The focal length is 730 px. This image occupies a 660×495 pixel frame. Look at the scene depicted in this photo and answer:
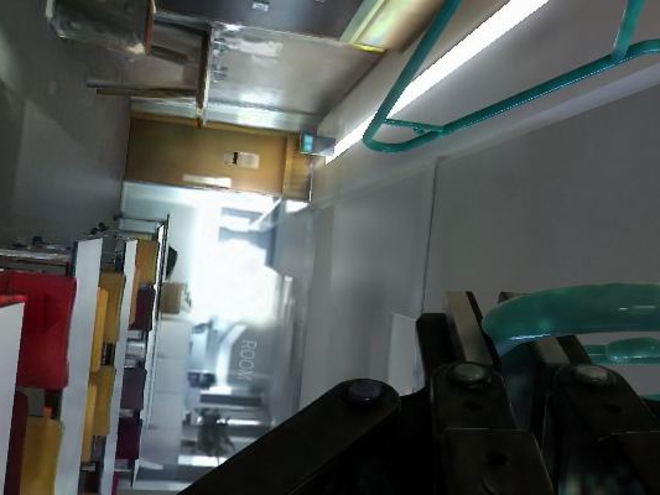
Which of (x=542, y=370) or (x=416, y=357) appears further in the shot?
(x=416, y=357)

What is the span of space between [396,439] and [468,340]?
0.032 meters

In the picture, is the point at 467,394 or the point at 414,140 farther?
the point at 414,140

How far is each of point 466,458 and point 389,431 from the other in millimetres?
23

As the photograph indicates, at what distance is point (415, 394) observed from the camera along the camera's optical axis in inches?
5.00

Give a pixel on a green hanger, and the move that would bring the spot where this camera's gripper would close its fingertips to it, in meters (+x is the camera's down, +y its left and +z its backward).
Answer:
(646, 46), offset (-0.138, -0.152, -0.256)

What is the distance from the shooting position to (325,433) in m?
0.108

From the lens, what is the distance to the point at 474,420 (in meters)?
0.110

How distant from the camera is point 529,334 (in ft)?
0.426

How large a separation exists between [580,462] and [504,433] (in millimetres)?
21

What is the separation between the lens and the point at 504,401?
4.51 inches

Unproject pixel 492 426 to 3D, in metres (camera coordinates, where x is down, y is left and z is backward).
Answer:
(0.027, -0.024, -0.108)

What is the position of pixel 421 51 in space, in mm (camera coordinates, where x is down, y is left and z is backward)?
(-121, -57, -446)

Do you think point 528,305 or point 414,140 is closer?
point 528,305

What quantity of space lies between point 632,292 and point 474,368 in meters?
0.029

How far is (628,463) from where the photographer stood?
0.093m

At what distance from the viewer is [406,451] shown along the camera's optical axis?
11.6 centimetres

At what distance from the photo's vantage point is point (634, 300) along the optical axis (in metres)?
0.120
